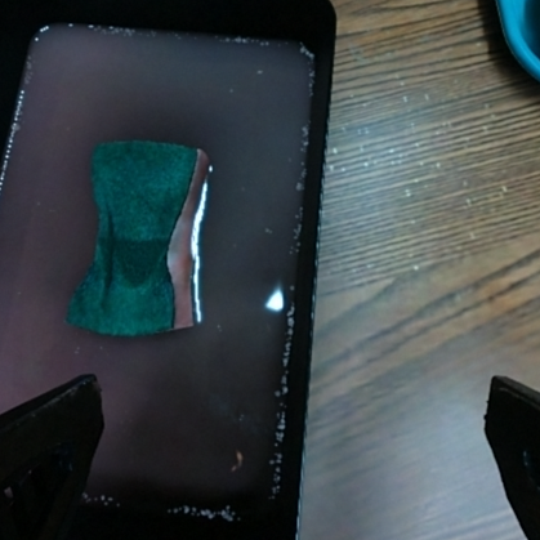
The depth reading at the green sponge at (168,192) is 164 mm.
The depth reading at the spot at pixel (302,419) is 146 mm.
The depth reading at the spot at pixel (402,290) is 186 mm.
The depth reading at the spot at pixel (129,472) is 184 mm.
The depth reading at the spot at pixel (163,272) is 167 mm.
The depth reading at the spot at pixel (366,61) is 189 mm.
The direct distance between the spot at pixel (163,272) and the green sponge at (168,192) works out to 38 mm.
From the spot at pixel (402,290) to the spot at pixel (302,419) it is 86 mm.
